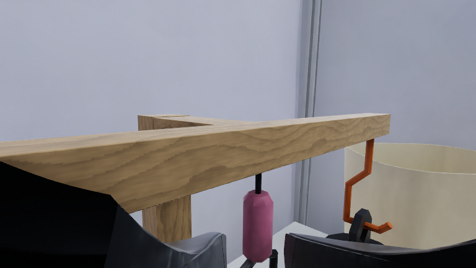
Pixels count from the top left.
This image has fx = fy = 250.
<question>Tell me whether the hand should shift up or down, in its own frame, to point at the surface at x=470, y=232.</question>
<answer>down</answer>
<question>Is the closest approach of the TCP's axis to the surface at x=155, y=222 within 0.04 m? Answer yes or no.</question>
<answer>No.</answer>
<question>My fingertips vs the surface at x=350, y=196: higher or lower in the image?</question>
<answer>Lower.</answer>
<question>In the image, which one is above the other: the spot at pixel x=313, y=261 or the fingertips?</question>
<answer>The fingertips.</answer>
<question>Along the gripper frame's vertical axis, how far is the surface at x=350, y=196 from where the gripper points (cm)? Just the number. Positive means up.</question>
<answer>-6.0</answer>
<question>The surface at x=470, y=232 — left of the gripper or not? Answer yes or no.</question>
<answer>No.</answer>
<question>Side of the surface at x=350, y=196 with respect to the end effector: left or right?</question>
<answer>right</answer>
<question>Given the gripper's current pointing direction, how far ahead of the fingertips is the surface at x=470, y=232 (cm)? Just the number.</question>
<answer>14.2</answer>
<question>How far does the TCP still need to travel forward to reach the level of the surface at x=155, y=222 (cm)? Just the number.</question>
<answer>3.6</answer>
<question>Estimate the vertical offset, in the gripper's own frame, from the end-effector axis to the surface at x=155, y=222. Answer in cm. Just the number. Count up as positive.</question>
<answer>-3.3</answer>
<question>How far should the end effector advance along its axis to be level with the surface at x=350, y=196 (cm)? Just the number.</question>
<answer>9.4</answer>
